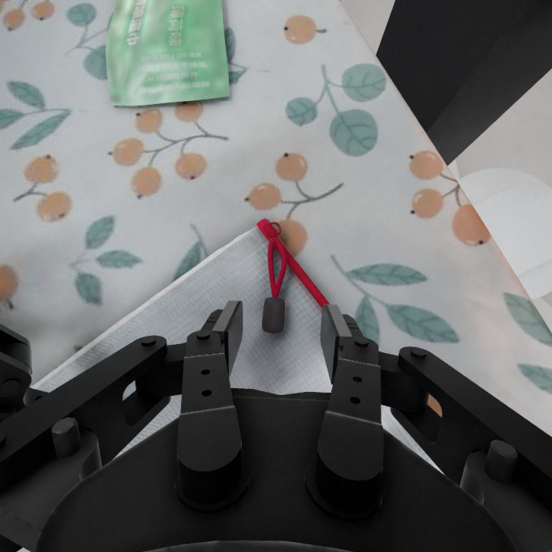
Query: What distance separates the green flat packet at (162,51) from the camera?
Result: approximately 20.7 centimetres
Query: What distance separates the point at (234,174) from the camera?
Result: approximately 20.3 centimetres
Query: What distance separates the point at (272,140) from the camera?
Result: approximately 20.5 centimetres
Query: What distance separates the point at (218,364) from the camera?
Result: approximately 8.8 centimetres
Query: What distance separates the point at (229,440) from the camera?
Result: approximately 5.9 centimetres
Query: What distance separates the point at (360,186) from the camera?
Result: approximately 19.9 centimetres
